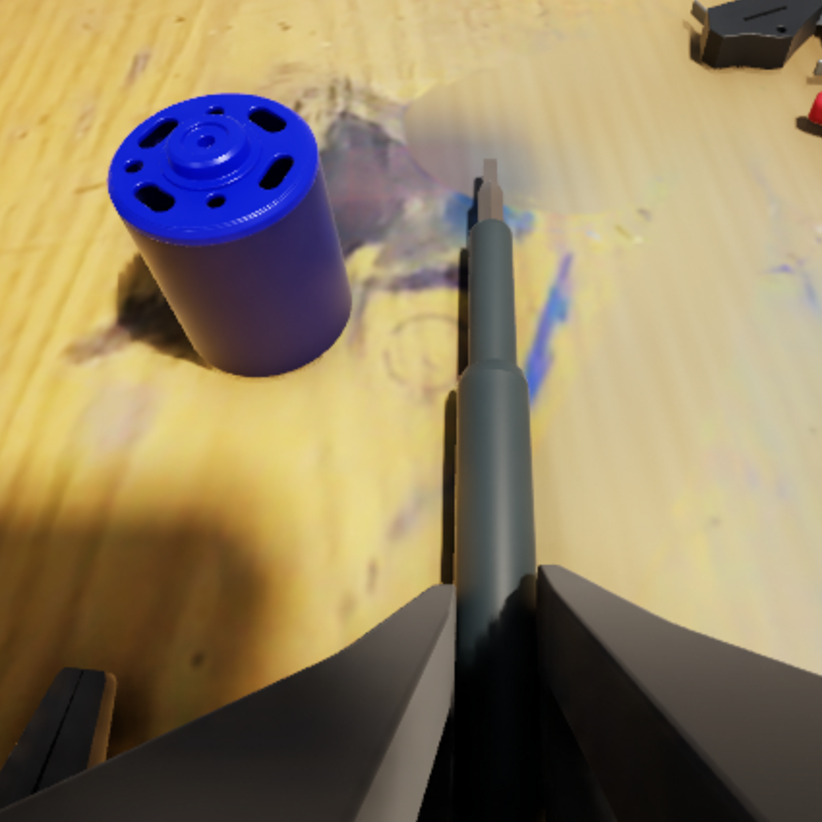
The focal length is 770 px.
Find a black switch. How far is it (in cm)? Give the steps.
Pixel: (739, 35)
Edges: (696, 20), (819, 20)
Size in the image = 819 − 696 = 123 px
Physical size ≈ 2.5 cm
Depth = focal length × physical size / size in the image = 770 × 2.5 / 123 = 15.7 cm
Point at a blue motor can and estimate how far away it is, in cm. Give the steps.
Pixel: (265, 294)
Edges: (176, 103), (319, 356)
Size in the image = √((319 − 176)² + (356 − 103)²) = 291 px
Physical size ≈ 4.1 cm
Depth = focal length × physical size / size in the image = 770 × 4.1 / 291 = 10.8 cm
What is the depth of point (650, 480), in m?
0.109
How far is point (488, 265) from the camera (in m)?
0.120
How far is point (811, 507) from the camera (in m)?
0.107
